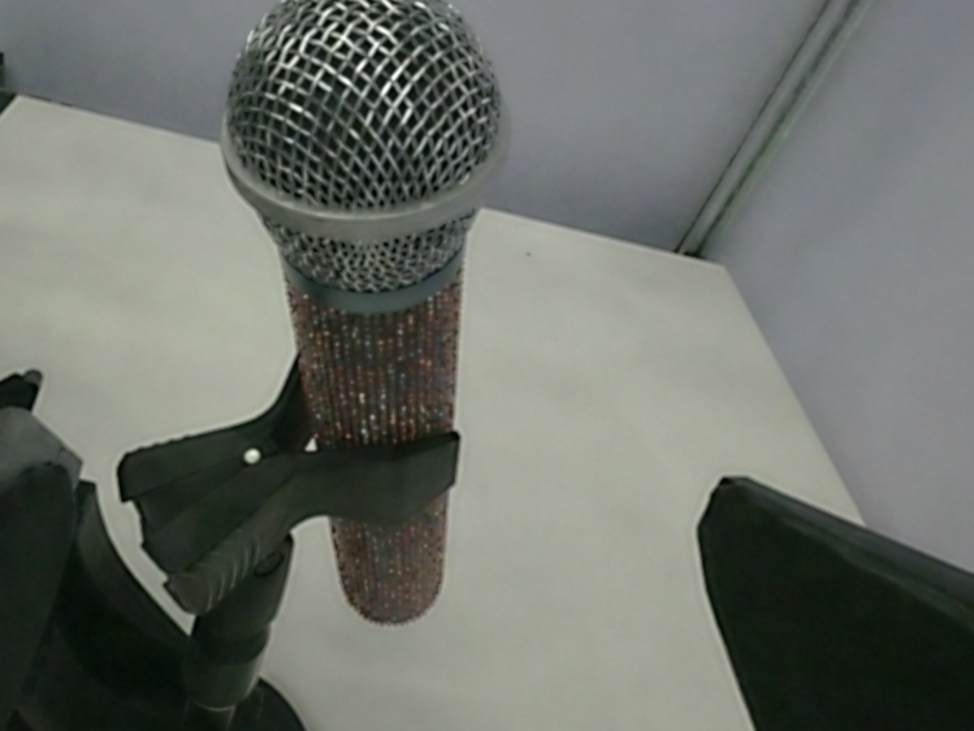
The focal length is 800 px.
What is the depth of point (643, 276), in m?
0.77
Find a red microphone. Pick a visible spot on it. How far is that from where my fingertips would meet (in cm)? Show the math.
Where the fingertips would meet: at (382, 462), depth ≈ 10.8 cm
Red microphone: at (394, 86), depth ≈ 12.1 cm
Forward = object depth - fingertip depth = 12.1 - 10.8 = 1.3 cm
Right of the fingertips ≈ 0.2 cm
Down from the fingertips ≈ -5.3 cm
Total distance = √(forward² + right² + down²) = √(1.3² + 0.2² + (-5.3)²) = 5.5 cm
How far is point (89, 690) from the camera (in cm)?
23.7
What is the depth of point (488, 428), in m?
0.55
